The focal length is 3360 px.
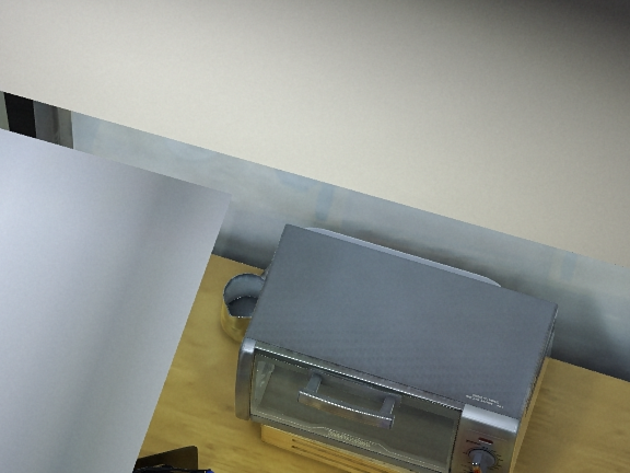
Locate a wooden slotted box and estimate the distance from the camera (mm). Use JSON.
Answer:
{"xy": [334, 453], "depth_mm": 4632}

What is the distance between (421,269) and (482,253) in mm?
163

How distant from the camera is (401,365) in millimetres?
4468

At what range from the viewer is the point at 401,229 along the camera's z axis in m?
4.669

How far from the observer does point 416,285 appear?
451.7cm

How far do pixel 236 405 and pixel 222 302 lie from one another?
0.763 feet

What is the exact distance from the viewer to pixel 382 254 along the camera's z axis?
14.883ft

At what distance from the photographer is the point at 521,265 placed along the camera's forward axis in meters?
4.659

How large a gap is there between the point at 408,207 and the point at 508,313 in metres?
0.222

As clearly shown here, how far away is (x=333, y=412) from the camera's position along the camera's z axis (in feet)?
14.567

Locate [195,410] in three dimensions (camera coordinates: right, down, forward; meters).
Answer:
(-0.167, 0.242, 4.703)

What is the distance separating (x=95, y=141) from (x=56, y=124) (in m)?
0.071

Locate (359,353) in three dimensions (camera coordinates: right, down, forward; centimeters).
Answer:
(5.9, 15.5, 447.5)

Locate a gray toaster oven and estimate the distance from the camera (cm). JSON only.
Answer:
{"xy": [463, 377], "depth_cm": 446.0}

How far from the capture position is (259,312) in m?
4.500

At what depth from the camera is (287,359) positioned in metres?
4.477
